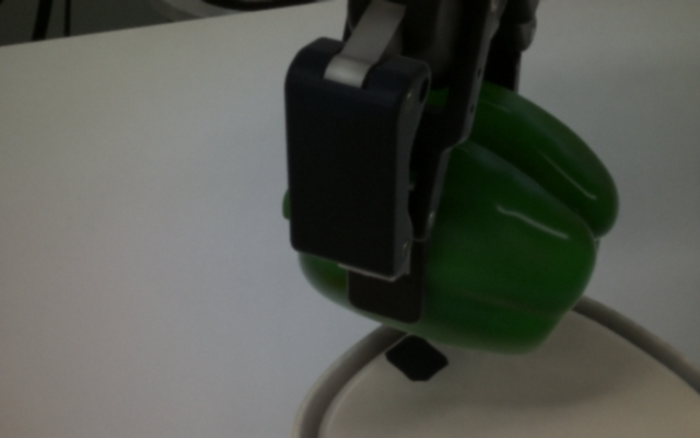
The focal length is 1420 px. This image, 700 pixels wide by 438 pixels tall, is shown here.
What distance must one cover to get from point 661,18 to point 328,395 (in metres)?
0.464

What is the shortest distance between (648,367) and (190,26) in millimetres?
450

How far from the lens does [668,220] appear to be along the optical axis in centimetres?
70.5

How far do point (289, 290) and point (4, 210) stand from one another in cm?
15.4

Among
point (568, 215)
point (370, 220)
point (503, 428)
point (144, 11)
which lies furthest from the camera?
point (144, 11)

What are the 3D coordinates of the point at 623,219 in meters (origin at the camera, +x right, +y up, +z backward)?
(0.136, 0.000, -0.705)

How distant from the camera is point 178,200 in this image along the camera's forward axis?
2.346 ft

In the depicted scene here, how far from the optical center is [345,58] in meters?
0.312

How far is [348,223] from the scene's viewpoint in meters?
0.334

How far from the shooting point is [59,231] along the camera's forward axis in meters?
0.699

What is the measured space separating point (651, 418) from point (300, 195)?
158mm

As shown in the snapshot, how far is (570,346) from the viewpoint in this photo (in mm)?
455

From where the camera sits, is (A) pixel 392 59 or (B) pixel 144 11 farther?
(B) pixel 144 11

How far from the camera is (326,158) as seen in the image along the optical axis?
322 millimetres

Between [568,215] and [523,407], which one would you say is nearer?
[568,215]

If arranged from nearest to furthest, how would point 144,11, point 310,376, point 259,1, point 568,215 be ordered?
point 568,215
point 310,376
point 259,1
point 144,11

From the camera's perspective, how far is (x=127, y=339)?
0.646 m

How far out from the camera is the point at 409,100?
30.9 cm

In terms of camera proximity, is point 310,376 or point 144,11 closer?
point 310,376

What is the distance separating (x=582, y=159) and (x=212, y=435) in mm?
260

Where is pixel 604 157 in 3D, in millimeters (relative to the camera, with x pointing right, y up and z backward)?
(133, 32, -740)

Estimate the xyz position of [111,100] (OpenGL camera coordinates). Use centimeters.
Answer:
(-13.0, 6.5, -77.5)

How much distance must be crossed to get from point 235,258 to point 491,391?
265 mm
